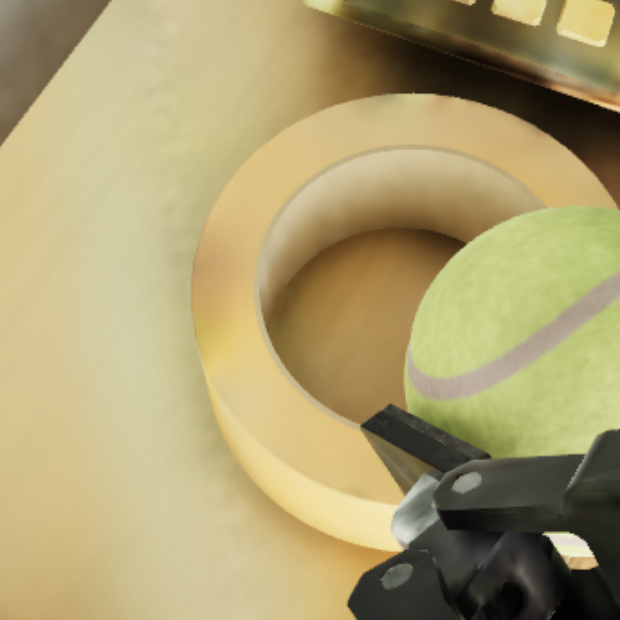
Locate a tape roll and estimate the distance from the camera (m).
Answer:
[433,164], 0.349 m

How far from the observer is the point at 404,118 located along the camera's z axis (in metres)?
0.346

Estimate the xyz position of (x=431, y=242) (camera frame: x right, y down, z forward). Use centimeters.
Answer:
(3.5, -2.0, 38.5)

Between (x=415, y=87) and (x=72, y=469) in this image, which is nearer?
(x=72, y=469)

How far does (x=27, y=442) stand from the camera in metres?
0.362

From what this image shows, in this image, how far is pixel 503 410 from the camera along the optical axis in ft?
0.724

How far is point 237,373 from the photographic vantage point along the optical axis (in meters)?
0.320

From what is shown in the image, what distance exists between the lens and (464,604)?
188 millimetres

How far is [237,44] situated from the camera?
0.409m

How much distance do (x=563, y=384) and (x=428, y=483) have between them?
2.7 cm

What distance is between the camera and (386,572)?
0.190m

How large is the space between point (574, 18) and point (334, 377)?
0.123m

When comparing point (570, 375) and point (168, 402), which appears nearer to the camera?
point (570, 375)

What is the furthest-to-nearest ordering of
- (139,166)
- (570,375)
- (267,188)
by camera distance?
(139,166)
(267,188)
(570,375)

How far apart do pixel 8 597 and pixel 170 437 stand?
2.34 inches

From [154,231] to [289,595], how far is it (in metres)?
0.111

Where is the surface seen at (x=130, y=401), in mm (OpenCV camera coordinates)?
(-50, 25, 367)

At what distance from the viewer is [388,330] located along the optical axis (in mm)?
375
